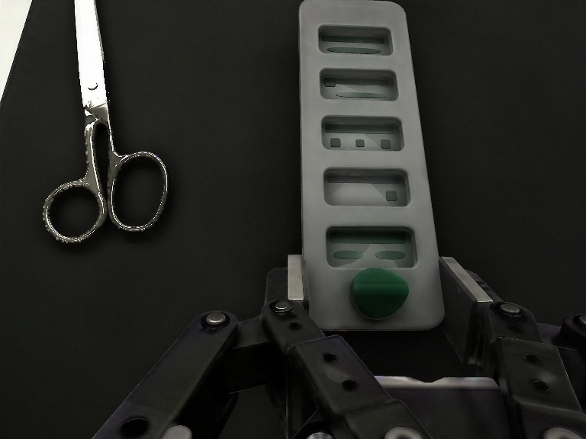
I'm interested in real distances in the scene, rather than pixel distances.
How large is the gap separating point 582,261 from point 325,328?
115 millimetres

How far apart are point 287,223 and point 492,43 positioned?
0.140 meters

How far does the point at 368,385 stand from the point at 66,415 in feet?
0.429

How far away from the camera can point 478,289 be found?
13.6 cm

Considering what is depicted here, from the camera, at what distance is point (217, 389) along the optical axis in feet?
0.374

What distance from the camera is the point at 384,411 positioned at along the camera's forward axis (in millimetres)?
74

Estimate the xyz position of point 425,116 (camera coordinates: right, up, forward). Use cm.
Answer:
(6.1, 4.8, 20.2)

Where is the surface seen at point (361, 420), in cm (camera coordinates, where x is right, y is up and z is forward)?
(1.1, -3.3, 7.2)

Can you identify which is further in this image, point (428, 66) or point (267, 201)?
point (428, 66)

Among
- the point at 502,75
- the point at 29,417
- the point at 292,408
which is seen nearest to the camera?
the point at 292,408

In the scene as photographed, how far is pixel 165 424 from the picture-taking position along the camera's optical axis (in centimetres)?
8.1

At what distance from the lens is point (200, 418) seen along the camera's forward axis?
0.314ft

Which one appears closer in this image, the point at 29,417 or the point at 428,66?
the point at 29,417

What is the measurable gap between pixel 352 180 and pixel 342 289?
0.046 m

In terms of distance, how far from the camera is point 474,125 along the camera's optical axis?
0.201 meters

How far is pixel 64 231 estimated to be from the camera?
0.184 meters

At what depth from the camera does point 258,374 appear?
117 millimetres

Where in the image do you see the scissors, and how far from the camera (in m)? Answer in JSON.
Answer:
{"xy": [97, 81], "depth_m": 0.203}
